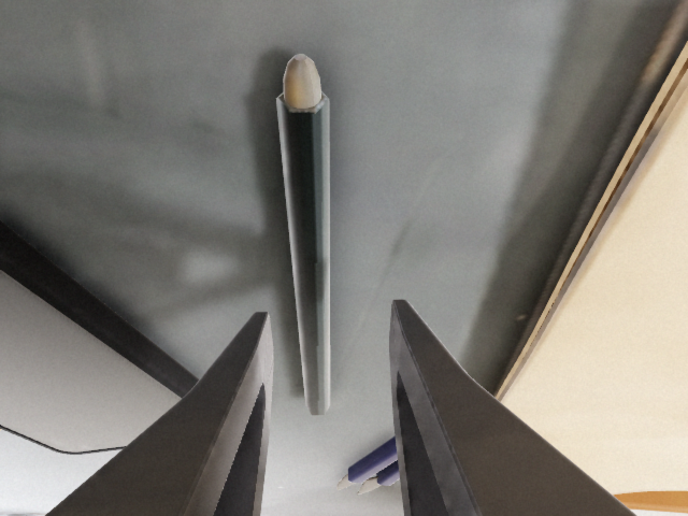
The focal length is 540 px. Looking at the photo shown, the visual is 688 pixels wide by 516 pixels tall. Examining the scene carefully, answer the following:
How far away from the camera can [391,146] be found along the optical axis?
0.11 meters

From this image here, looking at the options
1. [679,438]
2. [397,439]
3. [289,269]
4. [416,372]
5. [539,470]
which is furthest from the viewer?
[679,438]

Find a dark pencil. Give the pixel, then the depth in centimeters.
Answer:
(309, 174), 10.0 centimeters

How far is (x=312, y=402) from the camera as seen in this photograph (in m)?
0.18

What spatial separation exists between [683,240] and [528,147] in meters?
0.04

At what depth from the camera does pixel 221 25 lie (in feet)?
0.28

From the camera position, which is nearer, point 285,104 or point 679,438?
point 285,104

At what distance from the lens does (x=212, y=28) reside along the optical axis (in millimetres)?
86

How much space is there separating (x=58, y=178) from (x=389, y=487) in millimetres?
258

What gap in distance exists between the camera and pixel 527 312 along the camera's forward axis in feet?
0.51

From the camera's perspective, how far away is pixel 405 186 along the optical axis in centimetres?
11.4

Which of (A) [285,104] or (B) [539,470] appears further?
(A) [285,104]

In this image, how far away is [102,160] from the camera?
10.8 centimetres

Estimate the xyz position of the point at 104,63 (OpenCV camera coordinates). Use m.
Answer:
(-0.040, -0.033, 0.091)

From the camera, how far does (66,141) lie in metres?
0.10

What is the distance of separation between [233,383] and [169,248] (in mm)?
58

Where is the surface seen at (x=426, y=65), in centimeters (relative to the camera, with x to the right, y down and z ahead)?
(1.4, -3.3, 9.1)

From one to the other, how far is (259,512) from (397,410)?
0.03 metres
